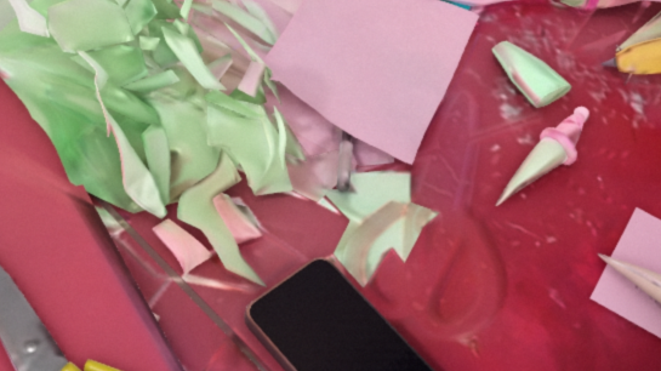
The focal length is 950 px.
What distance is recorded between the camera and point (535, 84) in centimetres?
83.2

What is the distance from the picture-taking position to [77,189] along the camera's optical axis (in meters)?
0.714

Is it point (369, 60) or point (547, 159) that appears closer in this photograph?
point (547, 159)

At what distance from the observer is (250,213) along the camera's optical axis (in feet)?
2.426

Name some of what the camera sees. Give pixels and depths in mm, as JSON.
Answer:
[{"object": "black phone", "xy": [314, 323], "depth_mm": 684}, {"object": "pink paper sheet", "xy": [388, 70], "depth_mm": 834}]

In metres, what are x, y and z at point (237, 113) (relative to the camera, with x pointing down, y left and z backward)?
(-0.055, 0.070, -0.717)

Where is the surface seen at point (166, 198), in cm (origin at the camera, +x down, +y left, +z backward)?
(0.9, 12.2, -71.3)

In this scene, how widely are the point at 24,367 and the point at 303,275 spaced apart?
203mm

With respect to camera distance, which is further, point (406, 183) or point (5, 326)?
point (406, 183)

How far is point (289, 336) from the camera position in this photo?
0.675 m

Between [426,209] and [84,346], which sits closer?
[84,346]

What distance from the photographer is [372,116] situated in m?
0.786

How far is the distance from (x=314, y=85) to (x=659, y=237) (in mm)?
310

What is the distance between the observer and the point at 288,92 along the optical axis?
0.806 meters

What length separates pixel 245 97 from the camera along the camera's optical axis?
74.4 centimetres

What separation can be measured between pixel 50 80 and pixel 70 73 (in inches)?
0.68

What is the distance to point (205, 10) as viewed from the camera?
0.791m

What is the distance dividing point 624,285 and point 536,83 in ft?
0.652
